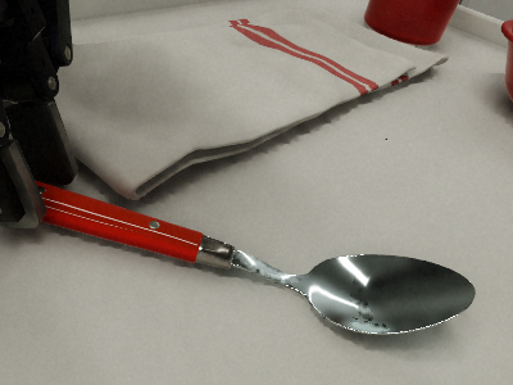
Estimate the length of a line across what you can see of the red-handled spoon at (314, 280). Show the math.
Physical span ≈ 15.5 cm
Edges: (71, 230), (463, 311)
Apparent span = √((463 − 71)² + (311 − 230)²) = 400 px
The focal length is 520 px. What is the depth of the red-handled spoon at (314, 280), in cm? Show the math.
Depth = focal length × physical span / apparent span = 520 × 15.5 / 400 = 20.1 cm
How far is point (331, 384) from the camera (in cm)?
18.2
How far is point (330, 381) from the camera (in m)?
0.18
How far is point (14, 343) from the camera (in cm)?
17.2
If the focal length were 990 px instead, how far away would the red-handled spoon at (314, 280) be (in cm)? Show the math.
Depth = focal length × physical span / apparent span = 990 × 15.5 / 400 = 38.4 cm
